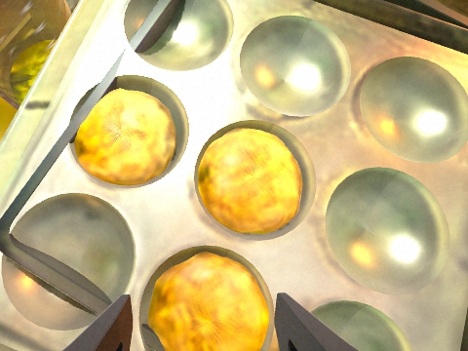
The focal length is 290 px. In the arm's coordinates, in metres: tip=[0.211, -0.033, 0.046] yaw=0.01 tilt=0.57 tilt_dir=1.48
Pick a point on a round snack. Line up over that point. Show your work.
Round snack: at (209, 283)
Spot straight below the gripper: (197, 289)
Error right in the picture ≈ 0.005 m
Error up in the picture ≈ 0.003 m
Picture right, in the arm's axes = (cos(yaw), sin(yaw)) = (cos(0.01), sin(0.01)) = (1.000, 0.010)
Picture up, in the arm's axes = (-sin(yaw), cos(yaw)) = (-0.010, 1.000)
Move = error right * picture right + error up * picture up = 0.005 * (1.000, 0.010) + 0.003 * (-0.010, 1.000) = (0.005, 0.003) m
New position = tip + move = (0.211, -0.033) + (0.005, 0.003) = (0.216, -0.030) m
Length of the move = sqrt(0.005^2 + 0.003^2) = 0.006 m
Already lined up (within 0.02 m)? 0.006 < 0.02, so yes
